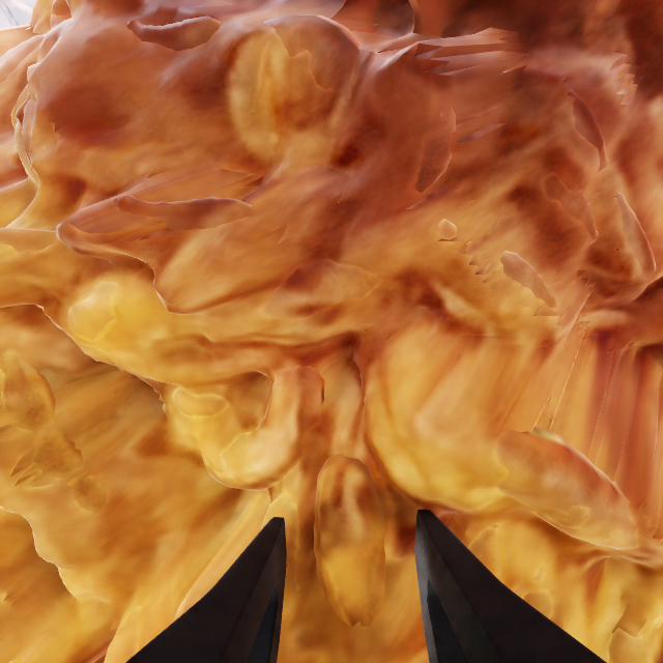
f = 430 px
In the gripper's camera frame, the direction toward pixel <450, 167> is up.
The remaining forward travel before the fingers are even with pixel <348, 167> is 4 cm.
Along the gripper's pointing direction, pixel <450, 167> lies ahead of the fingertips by 4 cm.
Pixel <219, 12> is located 15 cm from the end effector's fingertips.
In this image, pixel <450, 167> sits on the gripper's right.
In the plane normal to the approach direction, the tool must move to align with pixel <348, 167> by 0 cm to the left and 9 cm up.
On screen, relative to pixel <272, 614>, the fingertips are higher.
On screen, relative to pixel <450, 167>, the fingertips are lower.
